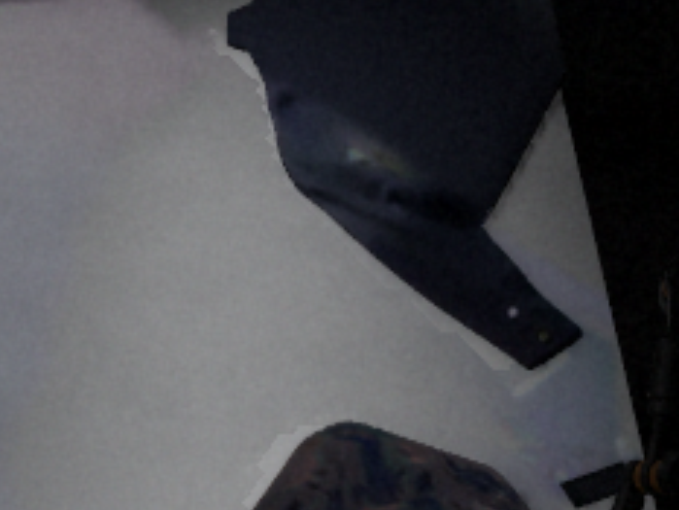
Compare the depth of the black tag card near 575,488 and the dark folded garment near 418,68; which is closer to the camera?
black tag card
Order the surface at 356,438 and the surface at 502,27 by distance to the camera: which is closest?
surface at 356,438
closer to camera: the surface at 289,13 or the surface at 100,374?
surface at 100,374
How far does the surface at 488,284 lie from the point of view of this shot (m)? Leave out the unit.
2.9
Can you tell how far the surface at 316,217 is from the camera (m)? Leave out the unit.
3.1
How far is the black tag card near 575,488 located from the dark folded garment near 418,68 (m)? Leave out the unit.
1.2
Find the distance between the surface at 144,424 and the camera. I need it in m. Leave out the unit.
2.7
